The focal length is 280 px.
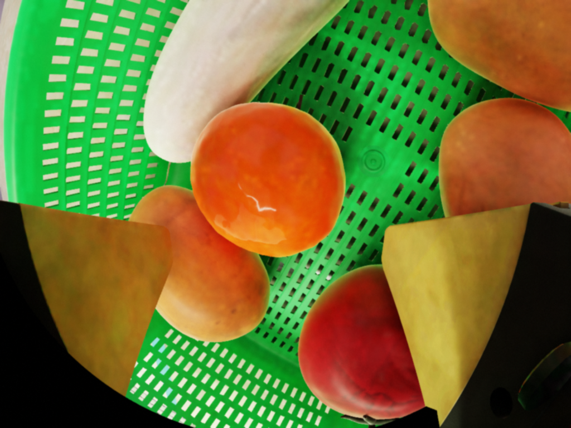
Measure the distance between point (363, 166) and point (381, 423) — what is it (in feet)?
0.364

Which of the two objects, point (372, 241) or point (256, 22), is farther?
point (372, 241)

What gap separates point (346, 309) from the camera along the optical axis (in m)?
0.093

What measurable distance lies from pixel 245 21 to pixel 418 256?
0.087 m

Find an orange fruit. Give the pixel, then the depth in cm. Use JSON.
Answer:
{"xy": [242, 191], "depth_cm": 8.0}

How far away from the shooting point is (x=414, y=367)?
78 millimetres

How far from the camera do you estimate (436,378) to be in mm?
50

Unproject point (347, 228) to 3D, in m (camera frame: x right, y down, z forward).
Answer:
(0.031, 0.007, 0.136)

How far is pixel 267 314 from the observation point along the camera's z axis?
0.569 ft

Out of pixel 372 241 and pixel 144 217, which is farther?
pixel 372 241

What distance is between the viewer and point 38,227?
34 mm

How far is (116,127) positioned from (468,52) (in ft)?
0.476

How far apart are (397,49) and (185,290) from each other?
0.457 feet

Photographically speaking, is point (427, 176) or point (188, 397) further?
point (188, 397)

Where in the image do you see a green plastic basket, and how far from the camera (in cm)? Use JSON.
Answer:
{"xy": [367, 153], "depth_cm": 12.0}

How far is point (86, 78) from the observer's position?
0.272ft

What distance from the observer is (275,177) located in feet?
0.254

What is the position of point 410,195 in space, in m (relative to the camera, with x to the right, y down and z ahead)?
(0.061, -0.009, 0.126)

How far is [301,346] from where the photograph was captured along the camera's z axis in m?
0.107
